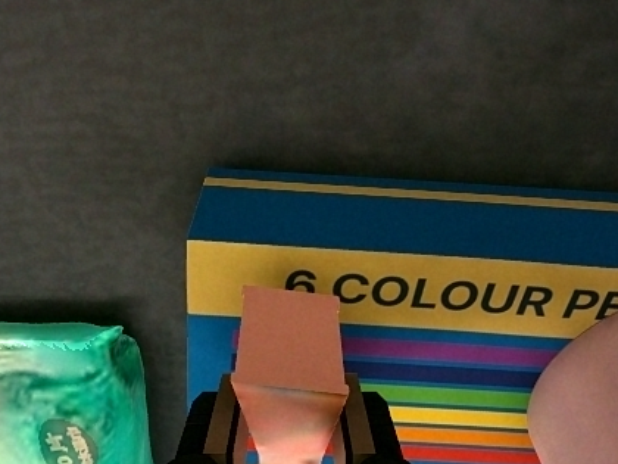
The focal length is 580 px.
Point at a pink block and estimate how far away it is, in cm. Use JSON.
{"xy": [287, 339], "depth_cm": 14.0}
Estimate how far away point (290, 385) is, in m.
0.128
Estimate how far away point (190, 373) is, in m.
0.190
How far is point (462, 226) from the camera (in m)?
0.181
